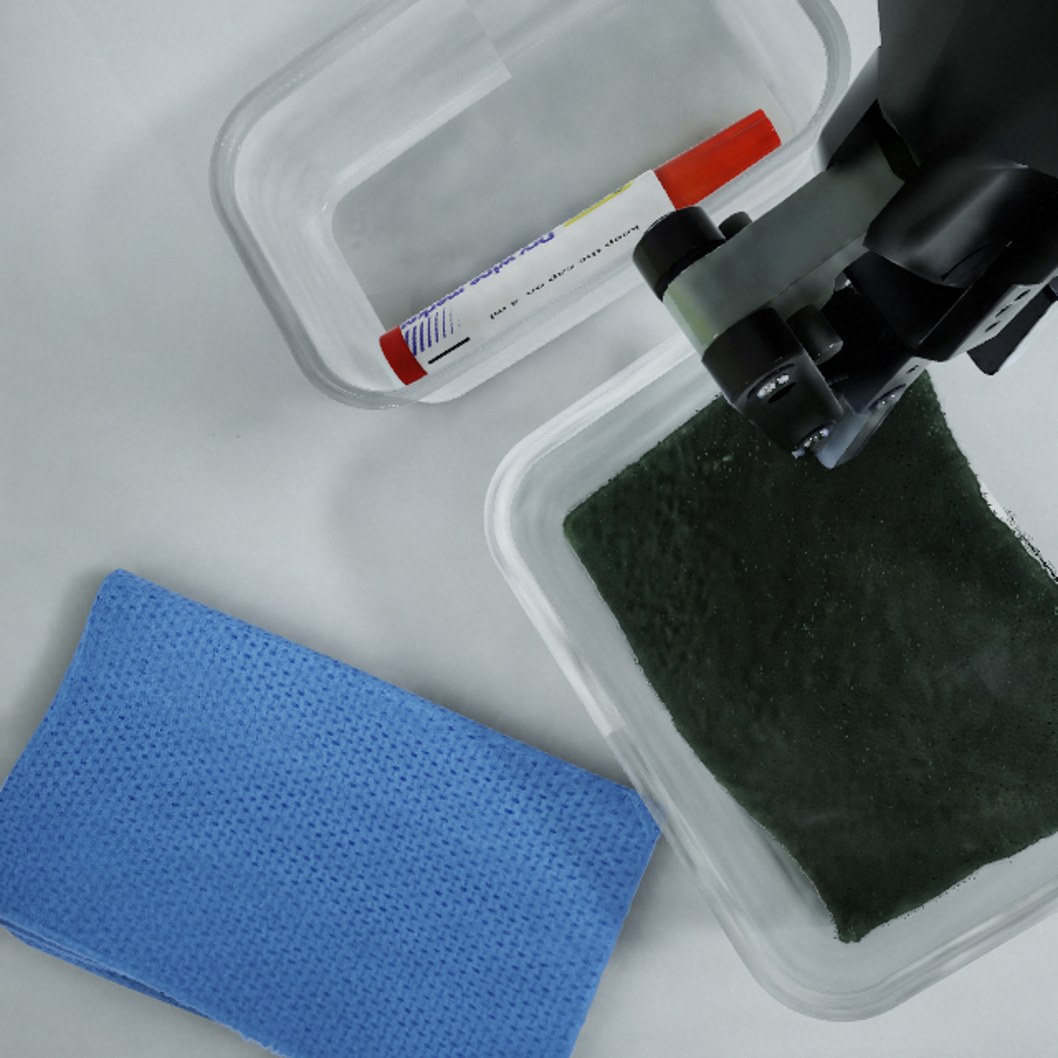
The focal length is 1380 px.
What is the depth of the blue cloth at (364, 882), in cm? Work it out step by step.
Actual size ≈ 19.4 cm
Edge pixels: (31, 736), (599, 986)
Apparent size = sqrt((599 - 31)^2 + (986 - 736)^2) = 621 px
Distance = focal length * actual size / apparent size = 1380 * 19.4 / 621 = 43.1 cm
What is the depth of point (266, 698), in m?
0.426
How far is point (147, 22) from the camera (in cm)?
48.4
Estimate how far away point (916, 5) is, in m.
0.150
